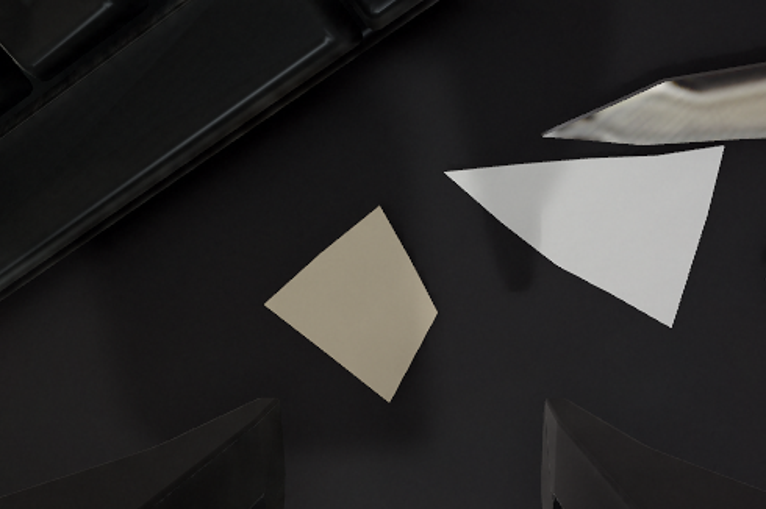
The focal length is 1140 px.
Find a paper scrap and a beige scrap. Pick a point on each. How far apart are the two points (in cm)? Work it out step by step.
Paper scrap: pixel (594, 230), depth ≈ 16.0 cm
Beige scrap: pixel (365, 269), depth ≈ 16.2 cm
Offset in the image plane ≈ 3.3 cm
Depth offset = 16.2 − 16.0 = 0.2 cm
Distance = √(offset in the image plane² + depth offset²) = √(3.3² + 0.2²) = 3.3 cm
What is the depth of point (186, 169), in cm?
14.6
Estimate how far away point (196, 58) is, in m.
0.134
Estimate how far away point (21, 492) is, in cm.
9.5
